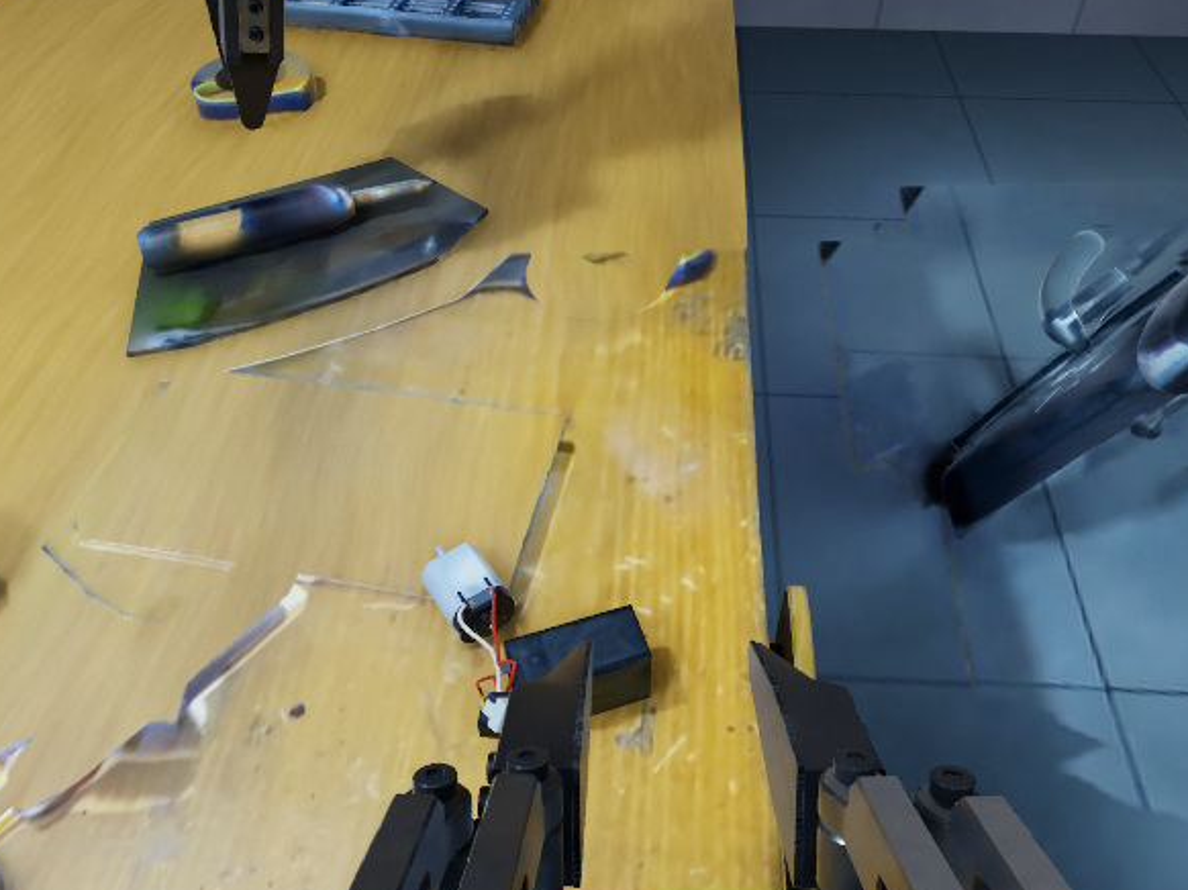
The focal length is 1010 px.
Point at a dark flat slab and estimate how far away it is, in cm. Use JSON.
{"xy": [378, 252], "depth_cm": 45.1}
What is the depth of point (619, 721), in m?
0.29
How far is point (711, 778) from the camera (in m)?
0.28
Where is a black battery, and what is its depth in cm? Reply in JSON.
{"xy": [615, 637], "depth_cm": 28.6}
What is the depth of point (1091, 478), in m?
1.50
